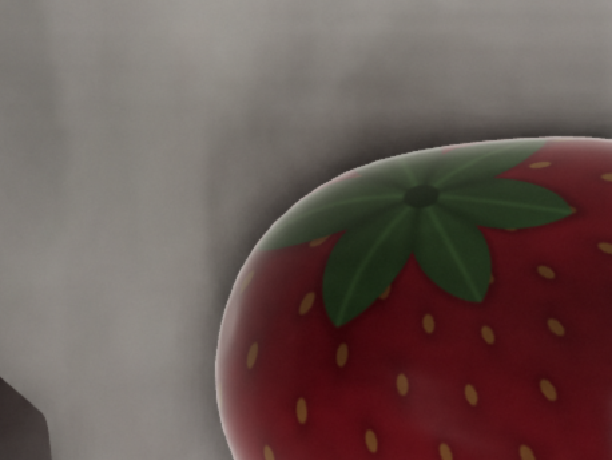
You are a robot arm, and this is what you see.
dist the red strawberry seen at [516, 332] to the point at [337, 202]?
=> 22mm
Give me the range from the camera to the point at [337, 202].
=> 111mm
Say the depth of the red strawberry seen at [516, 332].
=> 97mm
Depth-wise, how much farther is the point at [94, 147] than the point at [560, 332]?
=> 36mm
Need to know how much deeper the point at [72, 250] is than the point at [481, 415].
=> 37mm
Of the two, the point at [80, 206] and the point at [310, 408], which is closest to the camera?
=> the point at [310, 408]
